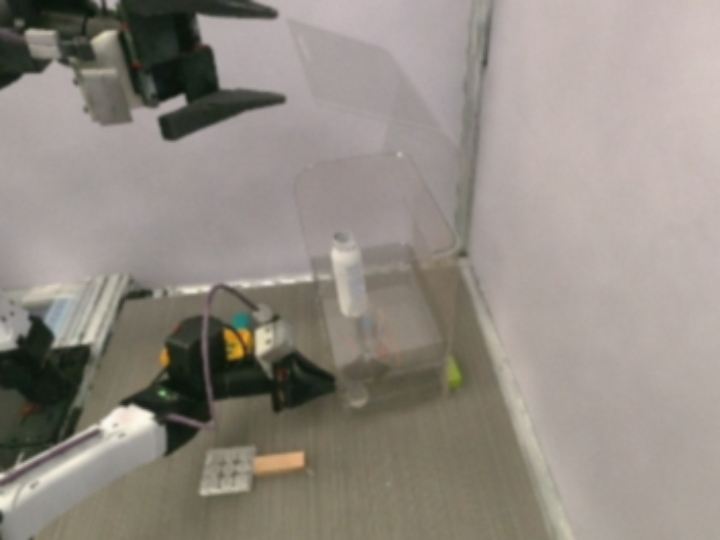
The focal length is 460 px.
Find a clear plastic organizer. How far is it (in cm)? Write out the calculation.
Pixel: (410, 337)
Endpoints: (372, 42), (389, 417)
Apparent size = √((389 - 372)² + (417 - 42)²) = 375 px
Actual size ≈ 50.9 cm
Distance = focal length · actual size / apparent size = 460 · 50.9 / 375 = 62.4 cm
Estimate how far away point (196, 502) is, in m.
0.67
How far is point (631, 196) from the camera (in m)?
0.42
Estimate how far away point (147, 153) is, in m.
0.83
